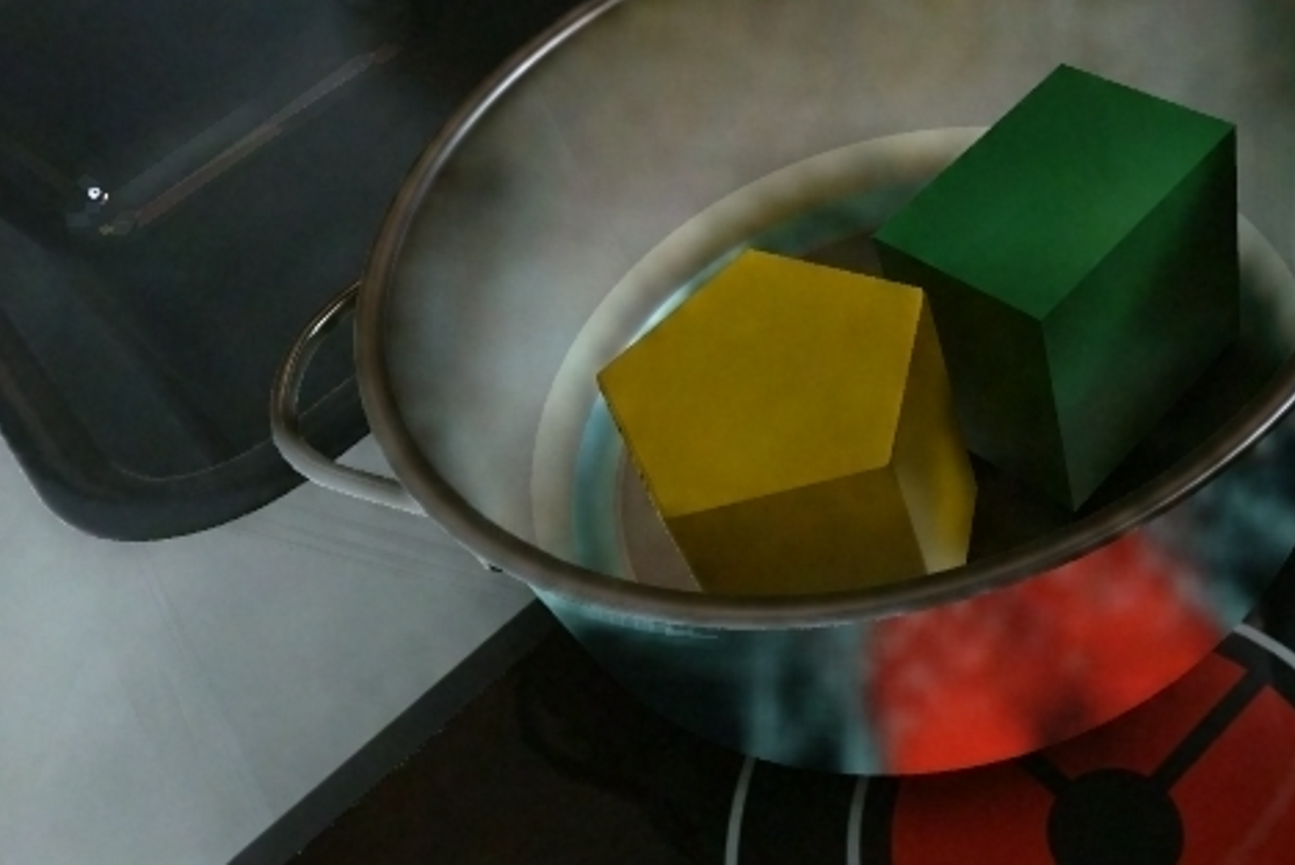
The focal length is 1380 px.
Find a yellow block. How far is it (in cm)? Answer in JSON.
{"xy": [832, 462], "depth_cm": 14.5}
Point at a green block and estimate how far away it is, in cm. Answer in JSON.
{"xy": [1047, 377], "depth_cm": 16.1}
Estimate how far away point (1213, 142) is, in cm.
16.5
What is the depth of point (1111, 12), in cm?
19.4
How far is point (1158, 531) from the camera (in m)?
0.130
